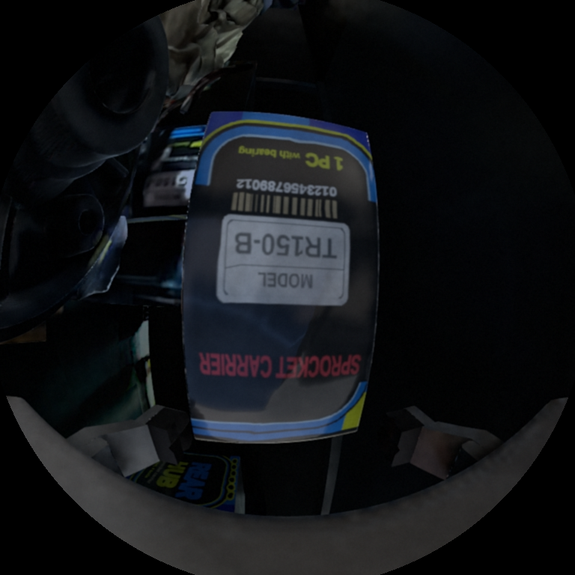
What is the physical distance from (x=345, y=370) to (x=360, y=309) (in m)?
0.025

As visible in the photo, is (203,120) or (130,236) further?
(203,120)

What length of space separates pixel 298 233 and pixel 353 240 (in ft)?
0.070

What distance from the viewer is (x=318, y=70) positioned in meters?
0.342

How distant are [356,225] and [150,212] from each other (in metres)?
0.117

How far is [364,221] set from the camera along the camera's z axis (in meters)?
0.075

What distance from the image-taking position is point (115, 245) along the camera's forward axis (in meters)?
0.096

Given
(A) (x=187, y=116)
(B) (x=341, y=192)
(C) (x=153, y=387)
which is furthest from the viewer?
(C) (x=153, y=387)

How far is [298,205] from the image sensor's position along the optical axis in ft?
0.240

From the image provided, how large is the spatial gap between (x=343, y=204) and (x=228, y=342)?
6.7 cm

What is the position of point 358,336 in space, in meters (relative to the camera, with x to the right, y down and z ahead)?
(0.027, 0.019, 0.076)

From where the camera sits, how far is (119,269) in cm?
10.4

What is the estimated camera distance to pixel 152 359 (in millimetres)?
283

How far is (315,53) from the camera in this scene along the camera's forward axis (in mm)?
358

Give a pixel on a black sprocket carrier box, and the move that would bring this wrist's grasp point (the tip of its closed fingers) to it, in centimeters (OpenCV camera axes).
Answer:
(269, 302), offset (-0.5, -5.1, 0.5)

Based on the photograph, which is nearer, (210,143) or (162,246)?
(210,143)

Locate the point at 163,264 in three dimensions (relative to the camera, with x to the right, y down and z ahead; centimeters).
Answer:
(-7.4, -1.4, 10.9)

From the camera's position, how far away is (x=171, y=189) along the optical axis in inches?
4.14
